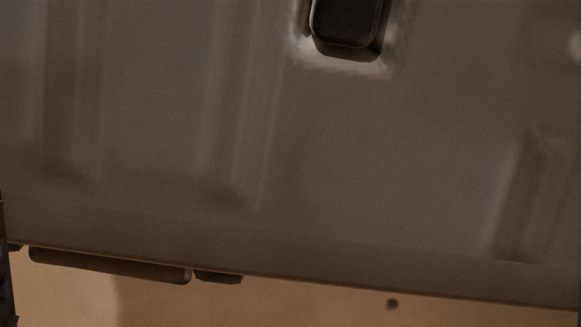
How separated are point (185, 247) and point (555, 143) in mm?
83

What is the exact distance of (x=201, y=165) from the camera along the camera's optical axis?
131 millimetres

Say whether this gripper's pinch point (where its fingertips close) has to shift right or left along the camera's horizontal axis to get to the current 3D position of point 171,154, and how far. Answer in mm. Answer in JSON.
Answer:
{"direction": "left", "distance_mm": 25}

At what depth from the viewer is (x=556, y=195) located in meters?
0.139

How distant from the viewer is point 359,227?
0.139 metres

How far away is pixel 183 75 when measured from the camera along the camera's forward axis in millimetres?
124

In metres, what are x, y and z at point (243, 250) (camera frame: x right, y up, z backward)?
(-0.010, -0.019, -0.139)

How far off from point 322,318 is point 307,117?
197 mm

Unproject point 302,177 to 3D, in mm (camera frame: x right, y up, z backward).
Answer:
(3, -3, -134)

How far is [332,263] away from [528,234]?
0.045 meters

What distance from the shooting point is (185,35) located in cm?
12.2

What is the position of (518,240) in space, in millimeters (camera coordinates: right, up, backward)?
(51, -17, -142)

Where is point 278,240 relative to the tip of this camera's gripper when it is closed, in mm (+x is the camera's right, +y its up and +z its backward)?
(-3, -2, -47)

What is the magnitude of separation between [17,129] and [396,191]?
79 millimetres

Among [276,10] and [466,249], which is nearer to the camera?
[276,10]

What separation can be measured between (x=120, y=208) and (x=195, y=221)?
1.6cm

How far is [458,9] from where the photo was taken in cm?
12.4

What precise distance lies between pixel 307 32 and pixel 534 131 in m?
0.053

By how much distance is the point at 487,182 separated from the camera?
5.42 inches

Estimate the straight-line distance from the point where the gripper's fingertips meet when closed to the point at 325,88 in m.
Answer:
0.047

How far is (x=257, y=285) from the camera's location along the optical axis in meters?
0.298

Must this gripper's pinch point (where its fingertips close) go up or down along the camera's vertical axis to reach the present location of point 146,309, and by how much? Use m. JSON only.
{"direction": "down", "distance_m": 0.054}

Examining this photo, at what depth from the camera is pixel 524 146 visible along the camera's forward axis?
0.135m
